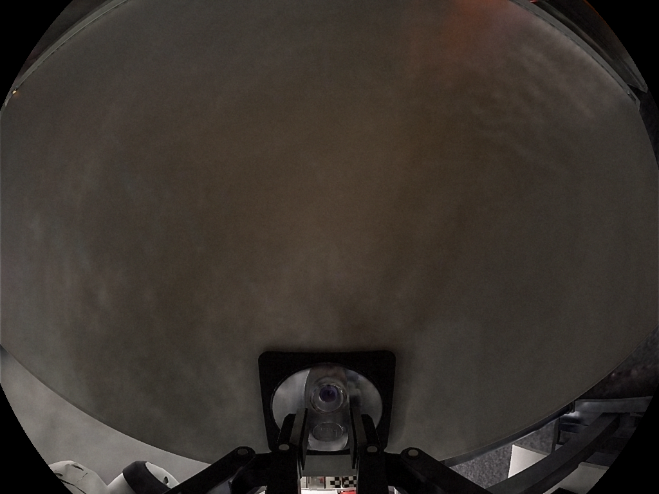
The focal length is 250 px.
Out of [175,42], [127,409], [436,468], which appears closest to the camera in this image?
[436,468]

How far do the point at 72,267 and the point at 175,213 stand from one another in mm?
140

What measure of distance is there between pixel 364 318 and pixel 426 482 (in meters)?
0.100

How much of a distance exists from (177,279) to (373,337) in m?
0.134

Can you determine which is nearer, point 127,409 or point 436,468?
point 436,468

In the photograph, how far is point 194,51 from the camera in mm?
155

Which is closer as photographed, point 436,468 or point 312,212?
point 436,468

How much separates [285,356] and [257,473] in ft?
0.240

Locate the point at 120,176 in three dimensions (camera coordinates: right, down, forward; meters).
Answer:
(-0.173, -0.058, 0.145)

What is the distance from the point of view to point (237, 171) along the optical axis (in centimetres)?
14.8

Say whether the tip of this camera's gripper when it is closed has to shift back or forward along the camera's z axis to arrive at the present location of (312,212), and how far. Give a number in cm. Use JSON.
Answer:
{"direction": "forward", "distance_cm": 2.0}

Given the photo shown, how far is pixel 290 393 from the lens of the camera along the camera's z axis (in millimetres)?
138

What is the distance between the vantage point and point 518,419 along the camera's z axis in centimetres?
14.2

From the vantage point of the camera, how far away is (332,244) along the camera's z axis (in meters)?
0.147

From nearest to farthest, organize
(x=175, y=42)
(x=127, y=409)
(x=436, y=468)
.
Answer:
1. (x=436, y=468)
2. (x=127, y=409)
3. (x=175, y=42)

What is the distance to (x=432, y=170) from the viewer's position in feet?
0.502

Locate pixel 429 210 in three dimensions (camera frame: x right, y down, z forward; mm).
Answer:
(66, -24, 151)

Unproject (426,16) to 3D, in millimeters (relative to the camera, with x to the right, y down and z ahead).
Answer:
(105, -249, 166)

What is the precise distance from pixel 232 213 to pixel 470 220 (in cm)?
16.0

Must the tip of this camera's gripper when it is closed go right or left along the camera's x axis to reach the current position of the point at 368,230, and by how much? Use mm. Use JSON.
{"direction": "right", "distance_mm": 24}

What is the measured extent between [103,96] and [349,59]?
10.42 inches

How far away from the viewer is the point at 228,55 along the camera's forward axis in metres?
0.155

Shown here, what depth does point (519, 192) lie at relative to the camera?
15.5cm

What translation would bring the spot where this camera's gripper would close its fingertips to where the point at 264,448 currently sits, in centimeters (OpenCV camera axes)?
(-4.8, 4.2, 0.7)

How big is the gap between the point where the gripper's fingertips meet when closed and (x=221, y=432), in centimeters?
8.7

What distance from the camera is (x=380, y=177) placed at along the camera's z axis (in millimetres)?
151
